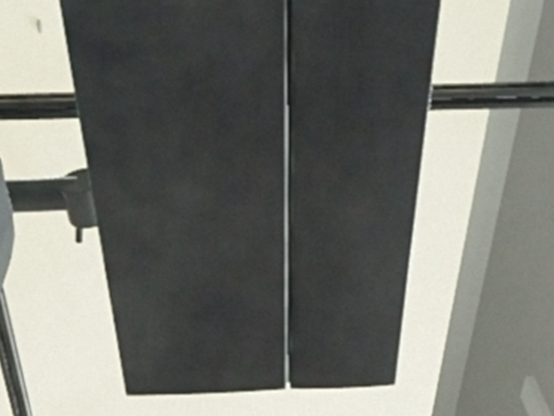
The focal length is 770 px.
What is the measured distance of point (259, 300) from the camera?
0.435 feet

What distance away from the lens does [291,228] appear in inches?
4.88

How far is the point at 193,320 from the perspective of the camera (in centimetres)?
13.4

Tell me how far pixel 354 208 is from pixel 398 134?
0.015 m

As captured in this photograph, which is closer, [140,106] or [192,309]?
[140,106]

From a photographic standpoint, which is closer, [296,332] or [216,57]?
[216,57]

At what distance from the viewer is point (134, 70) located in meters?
0.106

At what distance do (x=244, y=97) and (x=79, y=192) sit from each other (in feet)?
1.835

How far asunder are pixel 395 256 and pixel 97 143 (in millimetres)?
52

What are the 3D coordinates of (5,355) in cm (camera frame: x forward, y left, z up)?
(89.1, 31.7, -17.2)

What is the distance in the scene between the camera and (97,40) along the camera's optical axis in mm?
103

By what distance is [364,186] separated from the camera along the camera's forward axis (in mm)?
120

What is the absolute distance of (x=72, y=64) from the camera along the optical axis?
0.105 metres

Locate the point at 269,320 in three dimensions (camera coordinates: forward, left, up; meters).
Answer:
(0.135, 0.001, -0.019)

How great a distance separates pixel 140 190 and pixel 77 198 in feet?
1.805

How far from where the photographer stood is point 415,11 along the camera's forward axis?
103 mm

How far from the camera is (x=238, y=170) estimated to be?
0.117 m

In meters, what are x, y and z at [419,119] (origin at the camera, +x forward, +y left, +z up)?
(0.114, -0.021, 0.013)

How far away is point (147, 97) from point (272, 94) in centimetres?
1.8

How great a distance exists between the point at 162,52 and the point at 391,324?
2.52 inches
